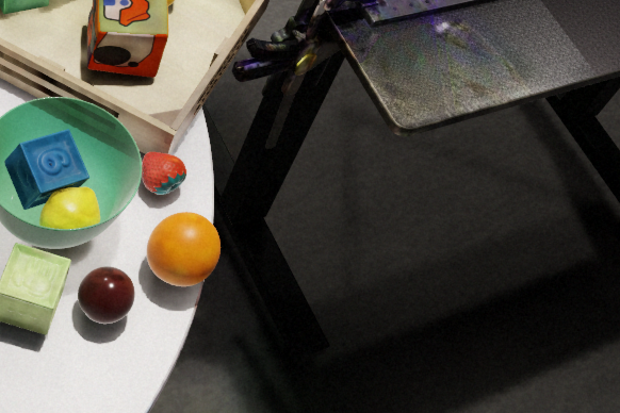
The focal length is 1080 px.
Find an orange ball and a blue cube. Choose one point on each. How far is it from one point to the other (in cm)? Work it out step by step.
Orange ball: pixel (170, 242), depth ≈ 102.7 cm
Blue cube: pixel (54, 165), depth ≈ 104.4 cm
Offset across the image ≈ 13.5 cm
Depth offset = 104.4 - 102.7 = 1.7 cm
Distance = sqrt(offset across the image^2 + depth offset^2) = sqrt(13.5^2 + 1.7^2) = 13.6 cm
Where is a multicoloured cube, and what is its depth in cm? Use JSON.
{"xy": [118, 35], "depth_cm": 114.9}
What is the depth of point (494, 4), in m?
1.400
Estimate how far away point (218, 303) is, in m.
1.906
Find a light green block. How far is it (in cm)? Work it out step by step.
Location: (25, 285)
Opposite edges: (18, 326), (42, 250)
Size in the image = sqrt((42 - 18)^2 + (326 - 250)^2) = 80 px
Physical size ≈ 7.5 cm
Distance = focal length * physical size / size in the image = 1080 * 7.5 / 80 = 101.2 cm
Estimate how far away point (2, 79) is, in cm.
116.9
